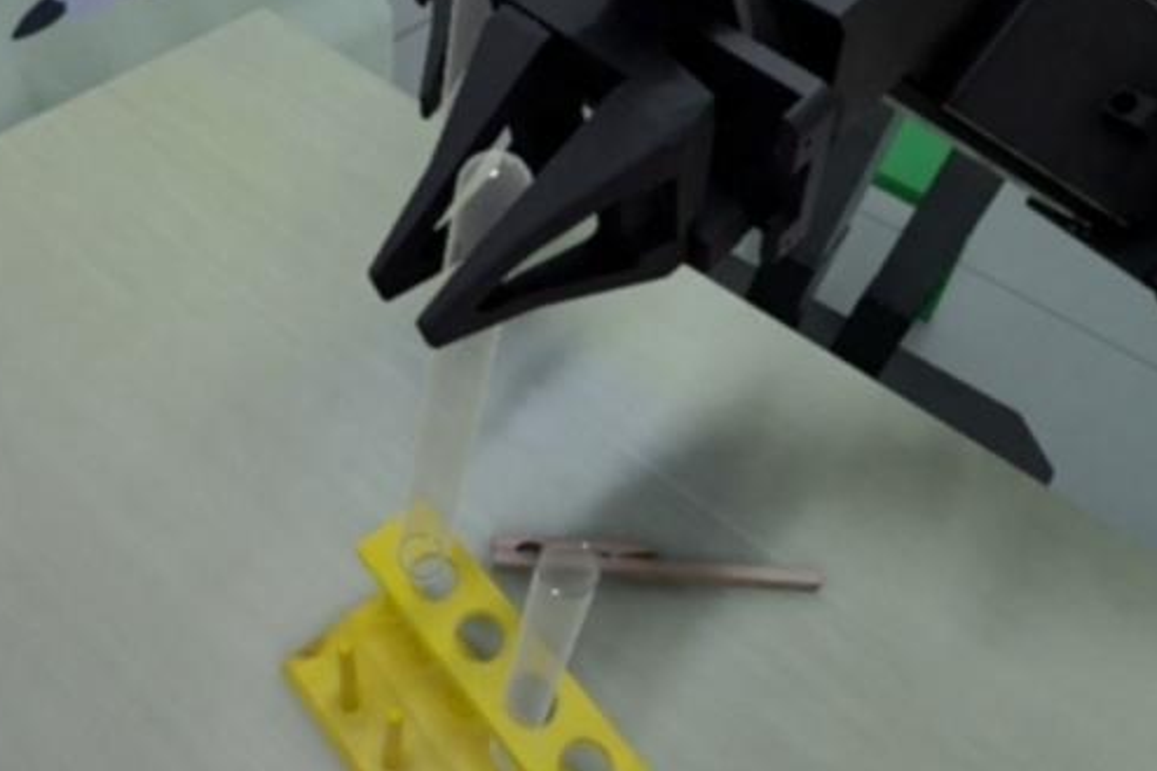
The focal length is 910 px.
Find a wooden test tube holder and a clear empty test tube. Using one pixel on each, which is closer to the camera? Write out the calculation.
Wooden test tube holder: at (624, 565), depth ≈ 49.6 cm
Clear empty test tube: at (457, 418), depth ≈ 28.6 cm
Depths: 28.6 < 49.6
Closer: clear empty test tube
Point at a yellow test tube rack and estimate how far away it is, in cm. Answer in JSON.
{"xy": [425, 769], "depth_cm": 42.0}
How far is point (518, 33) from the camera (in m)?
0.232
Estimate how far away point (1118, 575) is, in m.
0.523
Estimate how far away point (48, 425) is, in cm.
54.8
